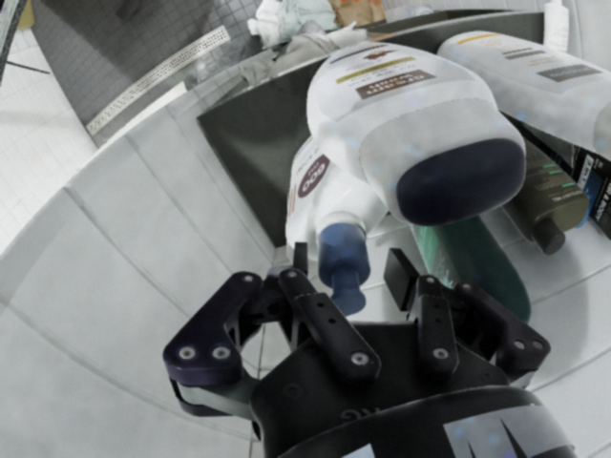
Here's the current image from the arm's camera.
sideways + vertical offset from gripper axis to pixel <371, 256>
5.3 cm to the right, then 6.2 cm down.
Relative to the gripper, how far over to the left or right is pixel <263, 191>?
7.2 cm to the left.
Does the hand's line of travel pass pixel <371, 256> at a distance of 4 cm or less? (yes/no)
No.
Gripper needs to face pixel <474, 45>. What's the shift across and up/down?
12.0 cm to the right, then 16.3 cm up.
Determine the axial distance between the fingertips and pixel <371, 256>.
13.1 cm.
